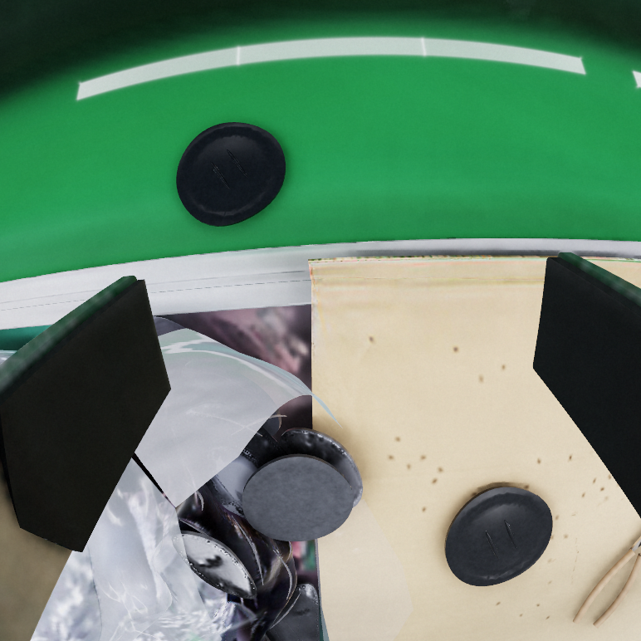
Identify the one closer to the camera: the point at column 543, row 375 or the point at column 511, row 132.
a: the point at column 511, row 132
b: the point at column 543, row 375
b
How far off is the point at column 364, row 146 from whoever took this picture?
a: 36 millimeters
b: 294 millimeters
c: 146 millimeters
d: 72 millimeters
b
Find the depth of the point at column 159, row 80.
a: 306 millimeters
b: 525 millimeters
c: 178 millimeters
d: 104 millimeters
a
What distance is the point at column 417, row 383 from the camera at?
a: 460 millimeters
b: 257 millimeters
b
